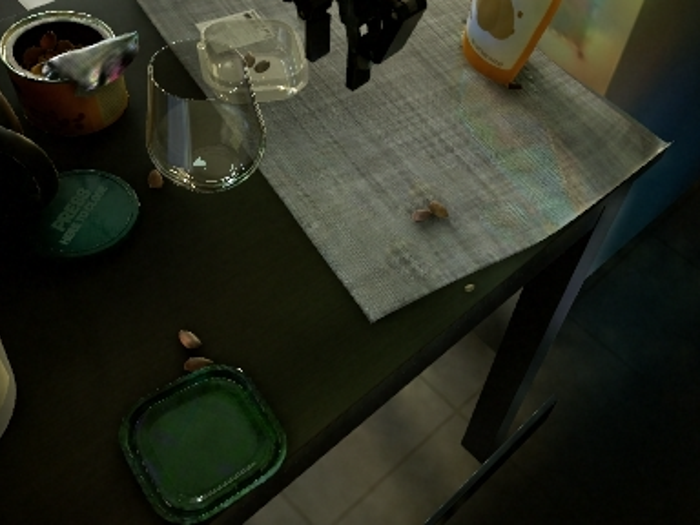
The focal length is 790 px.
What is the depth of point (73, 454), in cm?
50.0
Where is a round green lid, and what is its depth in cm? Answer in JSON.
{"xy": [86, 210], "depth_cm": 60.3}
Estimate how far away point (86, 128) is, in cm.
64.8
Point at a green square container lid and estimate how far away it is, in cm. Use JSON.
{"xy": [217, 427], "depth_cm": 52.3}
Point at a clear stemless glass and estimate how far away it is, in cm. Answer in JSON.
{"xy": [192, 135], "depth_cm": 56.9}
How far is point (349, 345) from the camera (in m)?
0.579
